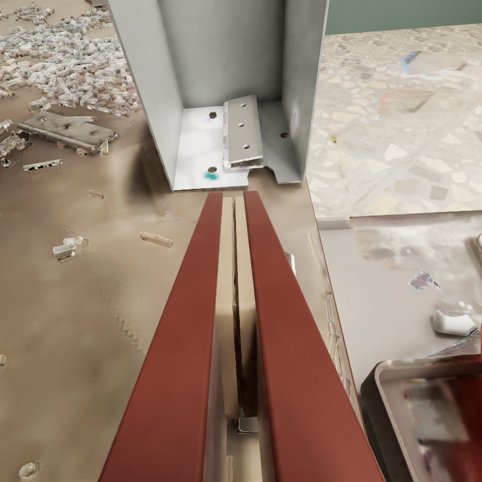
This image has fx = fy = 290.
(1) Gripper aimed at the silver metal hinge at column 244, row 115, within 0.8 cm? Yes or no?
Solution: No
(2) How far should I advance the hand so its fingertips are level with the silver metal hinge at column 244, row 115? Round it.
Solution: 11 cm
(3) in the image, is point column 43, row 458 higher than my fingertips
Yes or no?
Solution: No
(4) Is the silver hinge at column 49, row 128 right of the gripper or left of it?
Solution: Left
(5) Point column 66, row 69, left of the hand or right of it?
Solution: Left
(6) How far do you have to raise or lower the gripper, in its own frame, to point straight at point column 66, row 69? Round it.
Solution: Up 4 cm
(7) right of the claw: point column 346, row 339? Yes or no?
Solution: Yes
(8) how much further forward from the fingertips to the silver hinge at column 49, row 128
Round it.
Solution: 12 cm
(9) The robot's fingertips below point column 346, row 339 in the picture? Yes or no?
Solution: No
